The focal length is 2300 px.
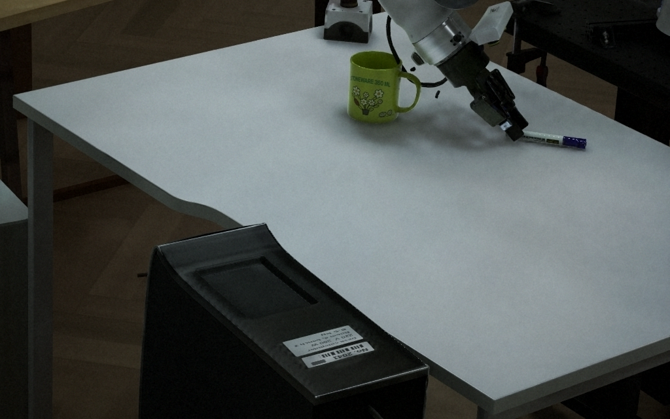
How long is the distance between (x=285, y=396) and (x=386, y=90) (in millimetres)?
1022

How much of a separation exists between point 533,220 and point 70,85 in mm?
865

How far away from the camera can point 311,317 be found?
293.5cm

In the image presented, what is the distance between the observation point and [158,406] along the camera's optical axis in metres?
3.138

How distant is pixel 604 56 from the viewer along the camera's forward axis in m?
3.926

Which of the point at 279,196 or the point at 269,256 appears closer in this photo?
the point at 269,256

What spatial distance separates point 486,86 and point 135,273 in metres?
1.361

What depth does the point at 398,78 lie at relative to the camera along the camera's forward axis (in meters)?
3.752

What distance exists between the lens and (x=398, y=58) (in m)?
3.760

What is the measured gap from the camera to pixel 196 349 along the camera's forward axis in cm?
300.4

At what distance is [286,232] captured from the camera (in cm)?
337.1

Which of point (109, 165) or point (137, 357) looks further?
point (137, 357)

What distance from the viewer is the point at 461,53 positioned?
366.5 cm

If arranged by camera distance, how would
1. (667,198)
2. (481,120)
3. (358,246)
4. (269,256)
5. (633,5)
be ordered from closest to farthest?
(269,256)
(358,246)
(667,198)
(481,120)
(633,5)

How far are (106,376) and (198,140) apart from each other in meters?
0.908

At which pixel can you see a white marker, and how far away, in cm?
(555,139), 371.4 cm

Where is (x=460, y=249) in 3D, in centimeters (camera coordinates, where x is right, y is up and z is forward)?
(18.3, -5.8, 335.3)

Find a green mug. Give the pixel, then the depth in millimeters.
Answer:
(379, 89), 3736 millimeters

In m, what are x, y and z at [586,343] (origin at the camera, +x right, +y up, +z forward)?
(0.341, -0.181, 3.108)
